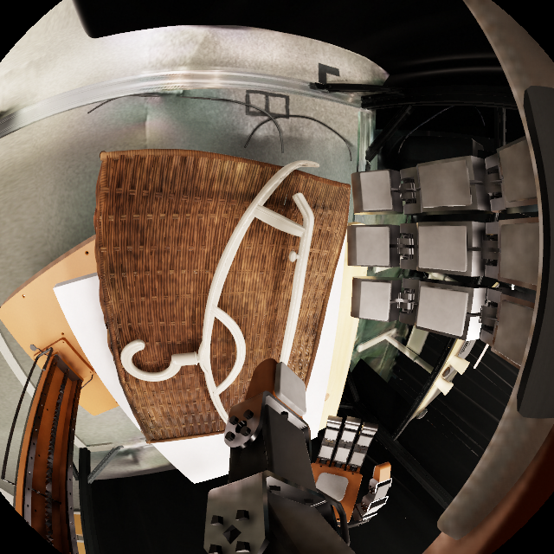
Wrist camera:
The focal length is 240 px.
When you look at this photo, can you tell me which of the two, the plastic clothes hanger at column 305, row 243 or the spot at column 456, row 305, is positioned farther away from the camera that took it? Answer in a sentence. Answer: Comparing the plastic clothes hanger at column 305, row 243 with the spot at column 456, row 305, the object at greater depth is the plastic clothes hanger at column 305, row 243.
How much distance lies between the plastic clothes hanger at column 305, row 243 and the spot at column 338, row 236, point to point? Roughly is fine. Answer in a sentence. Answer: The estimated distance from the spot at column 338, row 236 to the plastic clothes hanger at column 305, row 243 is 6 centimetres.
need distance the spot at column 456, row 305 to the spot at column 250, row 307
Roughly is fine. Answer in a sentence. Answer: The spot at column 456, row 305 and the spot at column 250, row 307 are 20 centimetres apart.
